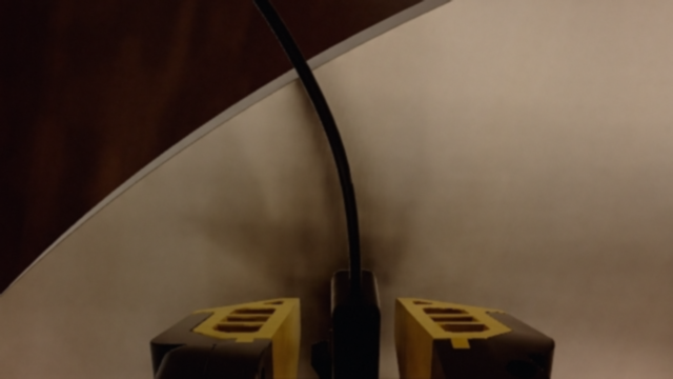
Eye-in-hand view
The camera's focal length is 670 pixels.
| the black power cord near <325, 121> camera distance (m) | 0.179 |
| the spot at pixel <196, 47> camera distance (m) | 0.930 |
| the spot at pixel <405, 178> camera distance (m) | 0.196 |
